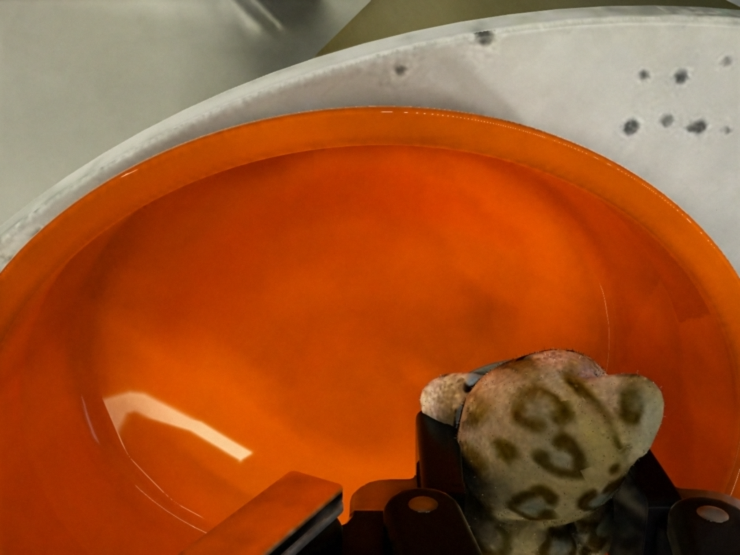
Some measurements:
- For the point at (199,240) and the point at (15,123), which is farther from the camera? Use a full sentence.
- As for the point at (199,240) and the point at (15,123), the farther away is the point at (15,123).
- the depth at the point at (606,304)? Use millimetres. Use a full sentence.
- The point at (606,304) lies at roughly 188 mm from the camera.
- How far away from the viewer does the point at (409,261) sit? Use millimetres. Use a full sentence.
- The distance between the camera and the point at (409,261) comes out to 176 mm.
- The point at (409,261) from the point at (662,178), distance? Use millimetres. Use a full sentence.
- Going straight from the point at (409,261) to the point at (662,178) covers 58 mm.
